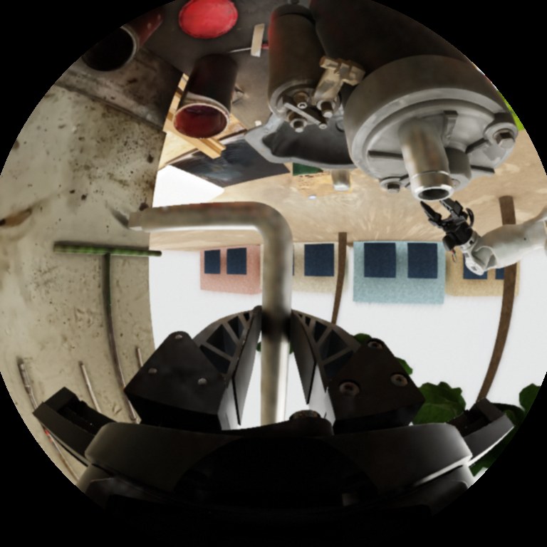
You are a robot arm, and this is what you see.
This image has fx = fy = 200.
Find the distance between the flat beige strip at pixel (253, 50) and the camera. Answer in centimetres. 22.3 cm
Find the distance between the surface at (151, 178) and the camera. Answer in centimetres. 26.5 cm
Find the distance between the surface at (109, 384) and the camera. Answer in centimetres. 19.6 cm
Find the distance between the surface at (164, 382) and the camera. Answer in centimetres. 3.9 cm
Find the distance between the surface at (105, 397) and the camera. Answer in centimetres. 18.5 cm
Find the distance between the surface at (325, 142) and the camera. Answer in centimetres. 45.4 cm
